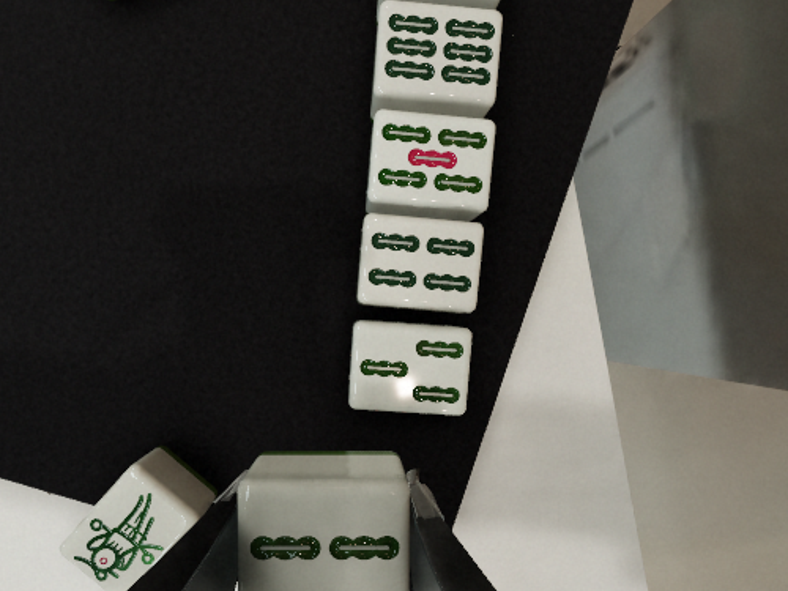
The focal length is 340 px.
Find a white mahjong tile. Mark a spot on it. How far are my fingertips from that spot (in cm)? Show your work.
Where the fingertips would meet: pixel (328, 492), depth ≈ 10.4 cm
White mahjong tile: pixel (347, 549), depth ≈ 8.5 cm
Ahead = object depth − fingertip depth = 8.5 − 10.4 = -1.9 cm
Right of the fingertips ≈ 0.6 cm
Down from the fingertips ≈ 0.5 cm
Total distance = √(ahead² + right² + down²) = √((-1.9)² + 0.6² + 0.5²) = 2.1 cm
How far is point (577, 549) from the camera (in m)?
0.157
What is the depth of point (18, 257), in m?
0.141
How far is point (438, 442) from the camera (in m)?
0.148
